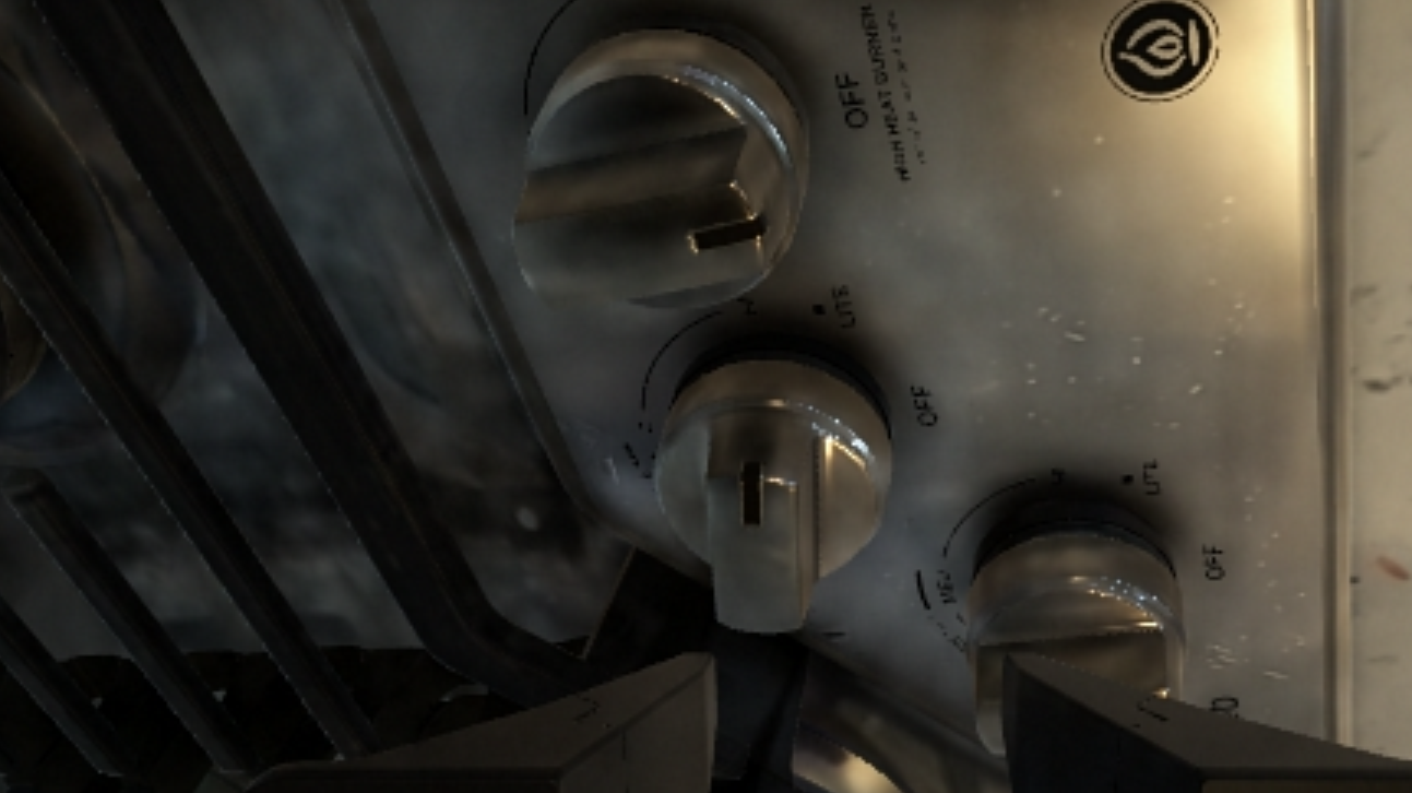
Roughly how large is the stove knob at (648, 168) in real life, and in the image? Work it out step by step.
Real size ≈ 4.3 cm
Edges: (524, 172), (808, 165)
Size in pixels = √((808 − 524)² + (172 − 165)²) = 284 px
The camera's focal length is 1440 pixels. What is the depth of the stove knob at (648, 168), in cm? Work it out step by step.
Depth = focal length × real size ÷ size in pixels = 1440 × 4.3 ÷ 284 = 21.8 cm
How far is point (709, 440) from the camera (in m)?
0.247
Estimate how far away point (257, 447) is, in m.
0.354
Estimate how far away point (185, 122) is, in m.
0.214
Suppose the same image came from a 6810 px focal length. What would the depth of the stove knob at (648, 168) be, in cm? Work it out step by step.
Depth = focal length × real size ÷ size in pixels = 6810 × 4.3 ÷ 284 = 103.1 cm
